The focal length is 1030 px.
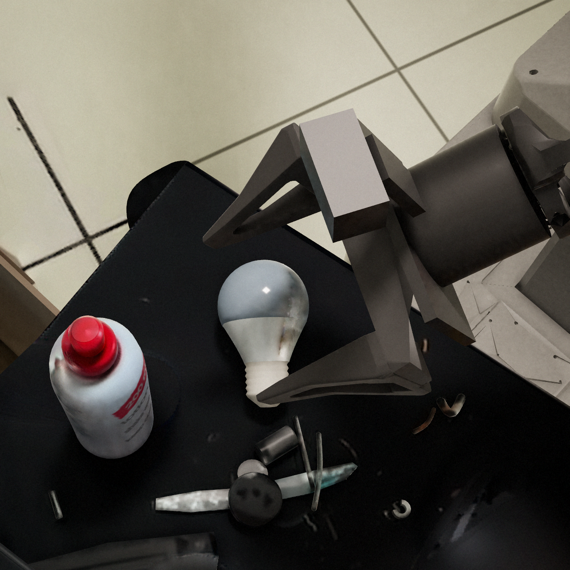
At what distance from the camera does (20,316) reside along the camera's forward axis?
3.788ft

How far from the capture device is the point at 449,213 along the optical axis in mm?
447

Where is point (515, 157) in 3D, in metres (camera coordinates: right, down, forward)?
(0.099, -0.055, 0.442)

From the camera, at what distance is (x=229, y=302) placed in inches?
23.53

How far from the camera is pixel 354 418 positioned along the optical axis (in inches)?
24.45

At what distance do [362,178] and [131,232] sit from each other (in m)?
0.299

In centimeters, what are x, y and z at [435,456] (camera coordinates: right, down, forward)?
(9.0, 10.3, 61.5)

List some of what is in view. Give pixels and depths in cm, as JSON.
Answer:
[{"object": "white bottle", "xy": [91, 406], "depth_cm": 50.2}, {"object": "thin grey rod", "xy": [317, 486], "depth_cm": 59.3}, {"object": "bent offcut", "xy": [442, 401], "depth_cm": 62.3}, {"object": "round black disc", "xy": [253, 504], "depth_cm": 58.3}, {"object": "light bulb", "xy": [267, 308], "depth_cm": 59.0}, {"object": "grey capacitor", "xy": [279, 445], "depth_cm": 59.7}]

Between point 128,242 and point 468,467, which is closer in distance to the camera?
point 468,467

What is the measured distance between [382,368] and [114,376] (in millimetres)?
136

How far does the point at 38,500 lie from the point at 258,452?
12.8cm

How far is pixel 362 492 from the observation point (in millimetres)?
604

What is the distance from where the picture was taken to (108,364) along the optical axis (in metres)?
0.488

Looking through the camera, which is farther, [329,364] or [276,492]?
[276,492]

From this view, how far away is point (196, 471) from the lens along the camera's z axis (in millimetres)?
601

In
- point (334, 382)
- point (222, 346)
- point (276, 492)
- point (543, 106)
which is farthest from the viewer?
point (543, 106)

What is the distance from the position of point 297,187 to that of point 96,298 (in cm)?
17.5

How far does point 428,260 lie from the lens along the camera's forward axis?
0.456 metres
